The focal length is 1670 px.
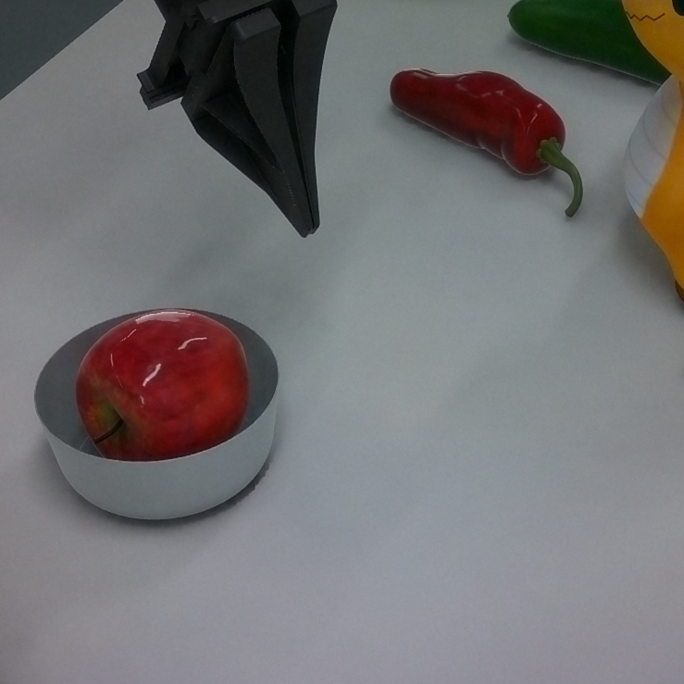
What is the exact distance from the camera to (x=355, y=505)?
79.9cm

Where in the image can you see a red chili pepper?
(503, 107)

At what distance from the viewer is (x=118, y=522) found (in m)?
0.798

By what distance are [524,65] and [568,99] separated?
0.055 metres

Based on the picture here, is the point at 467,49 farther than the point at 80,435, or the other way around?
the point at 467,49

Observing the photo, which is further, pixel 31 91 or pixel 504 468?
pixel 31 91

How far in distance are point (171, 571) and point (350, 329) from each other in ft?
0.651

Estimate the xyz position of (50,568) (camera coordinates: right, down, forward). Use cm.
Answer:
(-13.5, 10.5, 77.6)

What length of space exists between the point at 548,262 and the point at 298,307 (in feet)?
0.479

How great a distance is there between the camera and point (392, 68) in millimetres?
1144

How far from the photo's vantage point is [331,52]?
1.167 meters

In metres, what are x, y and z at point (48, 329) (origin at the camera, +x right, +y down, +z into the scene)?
(-0.163, -0.007, 0.925)

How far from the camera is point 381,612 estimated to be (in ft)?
2.439

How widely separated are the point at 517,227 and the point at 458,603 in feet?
0.998

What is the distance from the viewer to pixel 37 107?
3.690ft

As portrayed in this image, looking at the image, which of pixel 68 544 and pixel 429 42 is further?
pixel 429 42

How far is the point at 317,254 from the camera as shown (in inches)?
38.18

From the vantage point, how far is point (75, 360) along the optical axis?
83.8cm
